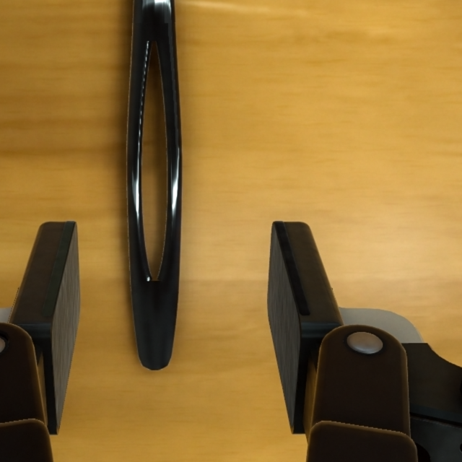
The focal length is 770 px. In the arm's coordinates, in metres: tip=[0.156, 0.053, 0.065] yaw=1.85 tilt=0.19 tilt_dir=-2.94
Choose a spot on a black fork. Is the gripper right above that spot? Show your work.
Black fork: pixel (154, 291)
Spot straight below the gripper: (170, 207)
Offset right in the image ≈ -0.005 m
Offset up in the image ≈ -0.024 m
Image right, in the arm's axes = (cos(yaw), sin(yaw)) = (cos(1.85), sin(1.85)) = (-0.276, 0.961)
Image up, in the arm's axes = (-sin(yaw), cos(yaw)) = (-0.961, -0.276)
Move = offset right * image right + offset up * image up = -0.005 * (-0.276, 0.961) + (-0.024) * (-0.961, -0.276) = (0.024, 0.002) m
Goal = tip + move = (0.156, 0.053) + (0.024, 0.002) = (0.180, 0.055) m
Distance to move = sqrt(0.024^2 + 0.002^2) = 0.024 m
Lined up (within 0.02 m)? 0.024 >= 0.02, so no
